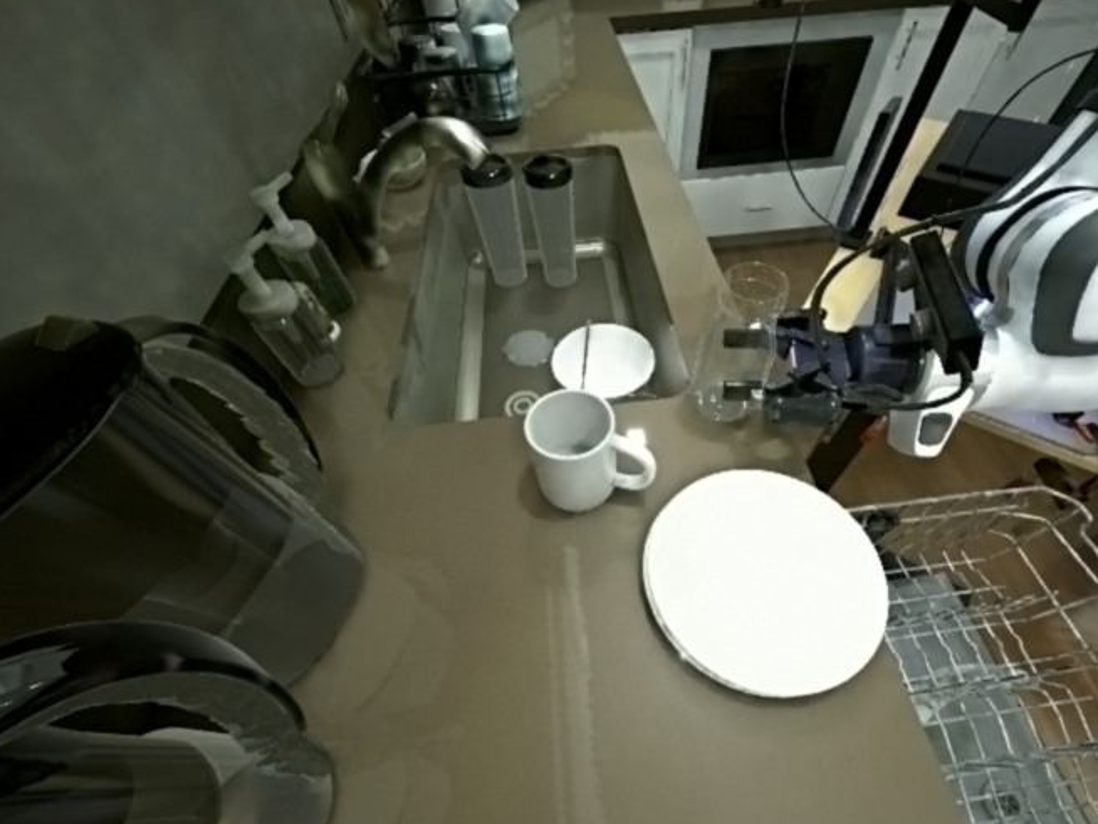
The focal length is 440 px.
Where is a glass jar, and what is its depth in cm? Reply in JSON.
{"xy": [747, 306], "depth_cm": 36.7}
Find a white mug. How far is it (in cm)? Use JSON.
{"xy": [578, 462], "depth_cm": 38.1}
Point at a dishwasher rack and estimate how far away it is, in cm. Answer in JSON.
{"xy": [937, 693], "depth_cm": 64.0}
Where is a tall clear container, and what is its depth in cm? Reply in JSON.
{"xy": [507, 265], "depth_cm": 98.8}
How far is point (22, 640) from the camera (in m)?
0.166
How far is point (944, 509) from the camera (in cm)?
143.8
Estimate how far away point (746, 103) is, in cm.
170.7
